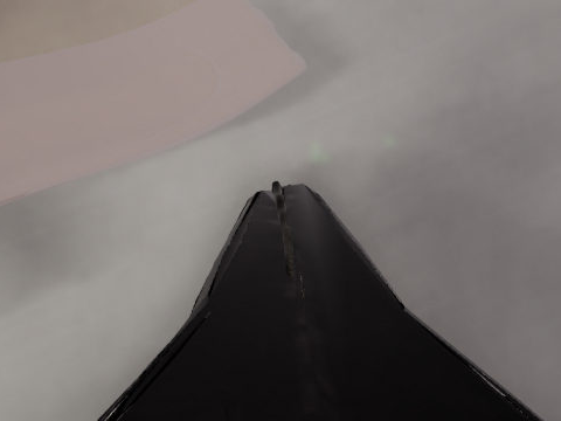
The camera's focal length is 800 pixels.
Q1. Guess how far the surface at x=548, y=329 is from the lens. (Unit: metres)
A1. Roughly 0.113 metres.

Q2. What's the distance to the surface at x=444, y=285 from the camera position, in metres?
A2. Roughly 0.111 metres.

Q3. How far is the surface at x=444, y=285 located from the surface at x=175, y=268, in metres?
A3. Roughly 0.037 metres.

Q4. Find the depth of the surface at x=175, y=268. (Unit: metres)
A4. Roughly 0.103 metres.

